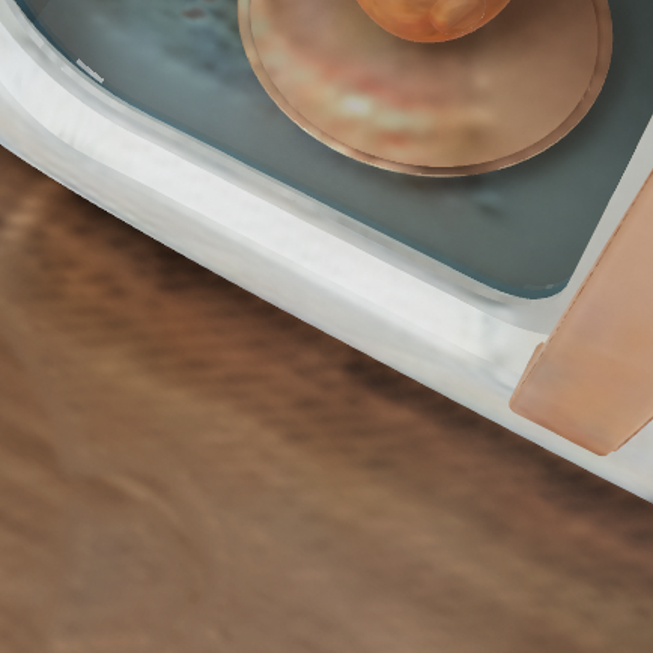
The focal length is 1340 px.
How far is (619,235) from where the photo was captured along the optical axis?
0.554 feet

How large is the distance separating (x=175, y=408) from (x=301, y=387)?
1.00 inches

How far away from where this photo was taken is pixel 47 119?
25.3 cm

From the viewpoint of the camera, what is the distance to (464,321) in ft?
0.791

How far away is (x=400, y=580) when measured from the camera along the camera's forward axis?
0.251m

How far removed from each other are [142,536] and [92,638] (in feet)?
0.070

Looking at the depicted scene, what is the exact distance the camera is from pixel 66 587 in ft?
0.800

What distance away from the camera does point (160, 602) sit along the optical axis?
0.802 ft

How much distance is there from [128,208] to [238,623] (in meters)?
0.083

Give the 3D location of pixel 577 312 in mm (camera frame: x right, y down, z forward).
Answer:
(35, -2, 189)

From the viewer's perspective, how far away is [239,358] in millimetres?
268

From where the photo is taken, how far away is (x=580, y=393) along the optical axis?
0.211 m

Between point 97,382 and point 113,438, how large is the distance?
0.012 meters

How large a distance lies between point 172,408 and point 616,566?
91mm

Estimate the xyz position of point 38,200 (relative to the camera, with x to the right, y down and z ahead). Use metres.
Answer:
(-0.060, -0.026, 0.279)

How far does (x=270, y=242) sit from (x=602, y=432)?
2.76 inches

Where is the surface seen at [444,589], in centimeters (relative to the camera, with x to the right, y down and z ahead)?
(2.2, 5.0, 25.1)

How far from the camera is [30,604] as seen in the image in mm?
242
